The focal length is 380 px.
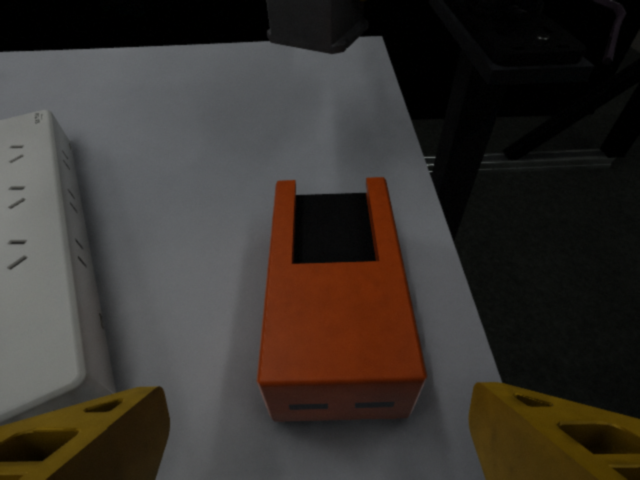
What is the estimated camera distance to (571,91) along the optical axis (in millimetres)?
1345

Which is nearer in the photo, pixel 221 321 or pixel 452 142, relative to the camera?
pixel 221 321

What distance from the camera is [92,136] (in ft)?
0.908

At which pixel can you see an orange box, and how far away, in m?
(317, 283), 0.138 m

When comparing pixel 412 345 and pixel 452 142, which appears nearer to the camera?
pixel 412 345

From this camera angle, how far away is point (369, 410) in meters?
0.131

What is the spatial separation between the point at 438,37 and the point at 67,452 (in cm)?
139.1

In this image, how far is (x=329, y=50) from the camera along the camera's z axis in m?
0.168

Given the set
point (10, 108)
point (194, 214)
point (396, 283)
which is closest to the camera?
point (396, 283)

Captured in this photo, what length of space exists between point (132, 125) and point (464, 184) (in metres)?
0.385

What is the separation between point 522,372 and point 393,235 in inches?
30.77

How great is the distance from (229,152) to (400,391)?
0.641 ft

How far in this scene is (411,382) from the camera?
114mm

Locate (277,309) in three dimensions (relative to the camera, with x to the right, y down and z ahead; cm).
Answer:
(-1.5, 2.4, 13.1)

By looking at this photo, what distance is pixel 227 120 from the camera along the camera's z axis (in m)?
0.286

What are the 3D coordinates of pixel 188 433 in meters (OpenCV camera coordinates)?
(-0.048, 0.071, 0.139)

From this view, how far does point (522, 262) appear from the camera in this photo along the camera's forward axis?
967 mm

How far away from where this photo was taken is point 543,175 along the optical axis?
1.197 m
